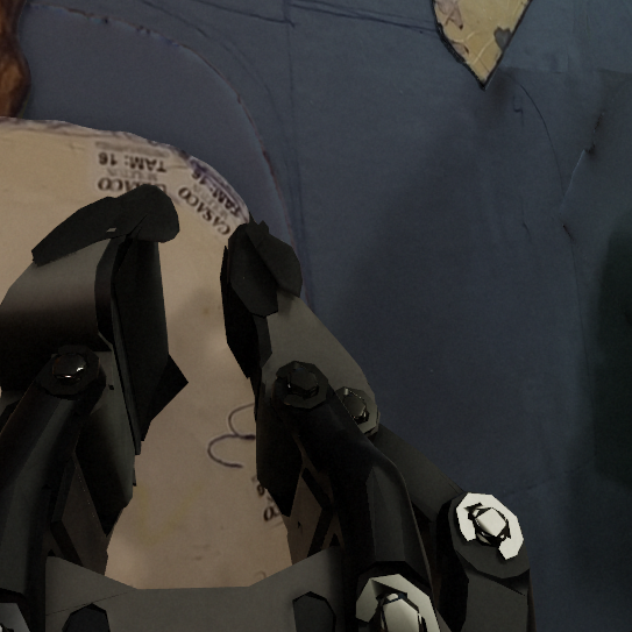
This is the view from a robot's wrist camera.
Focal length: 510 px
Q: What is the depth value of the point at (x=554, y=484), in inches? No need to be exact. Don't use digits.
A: Fourteen inches
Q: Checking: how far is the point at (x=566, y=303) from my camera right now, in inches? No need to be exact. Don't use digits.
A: Fifteen inches
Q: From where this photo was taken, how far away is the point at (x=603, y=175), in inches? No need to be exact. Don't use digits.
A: Sixteen inches
